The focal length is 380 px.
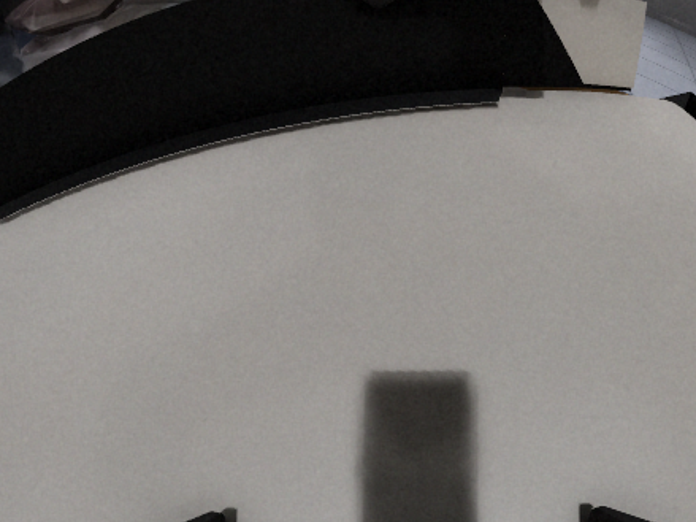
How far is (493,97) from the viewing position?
17.4 centimetres

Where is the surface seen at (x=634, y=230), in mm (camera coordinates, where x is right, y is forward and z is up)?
(106, 114, 13)

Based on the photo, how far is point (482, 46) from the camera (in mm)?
168

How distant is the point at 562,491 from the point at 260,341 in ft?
0.283

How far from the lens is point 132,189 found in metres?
0.158

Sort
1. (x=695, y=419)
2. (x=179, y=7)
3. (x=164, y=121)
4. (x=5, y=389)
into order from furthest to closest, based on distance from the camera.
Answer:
1. (x=164, y=121)
2. (x=179, y=7)
3. (x=5, y=389)
4. (x=695, y=419)

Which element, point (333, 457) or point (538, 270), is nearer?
point (333, 457)

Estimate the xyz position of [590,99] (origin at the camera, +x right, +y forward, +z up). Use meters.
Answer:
(0.141, 0.182, 0.100)

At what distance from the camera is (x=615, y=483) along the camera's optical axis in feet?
0.213

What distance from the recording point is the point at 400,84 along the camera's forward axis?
17.8 cm

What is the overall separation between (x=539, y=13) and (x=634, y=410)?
19.3 centimetres

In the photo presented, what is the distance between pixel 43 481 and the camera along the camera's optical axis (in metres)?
0.077

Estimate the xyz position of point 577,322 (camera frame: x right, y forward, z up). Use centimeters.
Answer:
(6.5, 9.5, -1.7)

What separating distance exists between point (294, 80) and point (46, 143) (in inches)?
5.62

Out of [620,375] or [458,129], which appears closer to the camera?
[620,375]

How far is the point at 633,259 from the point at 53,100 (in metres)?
0.272

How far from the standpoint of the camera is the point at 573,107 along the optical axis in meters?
0.174

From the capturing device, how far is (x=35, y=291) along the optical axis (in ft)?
0.411

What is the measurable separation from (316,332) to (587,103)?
197 millimetres

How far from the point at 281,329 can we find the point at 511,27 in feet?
0.600

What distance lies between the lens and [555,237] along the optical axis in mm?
116

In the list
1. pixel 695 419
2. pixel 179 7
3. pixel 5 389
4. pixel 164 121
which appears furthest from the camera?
pixel 164 121

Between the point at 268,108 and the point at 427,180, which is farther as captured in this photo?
the point at 268,108
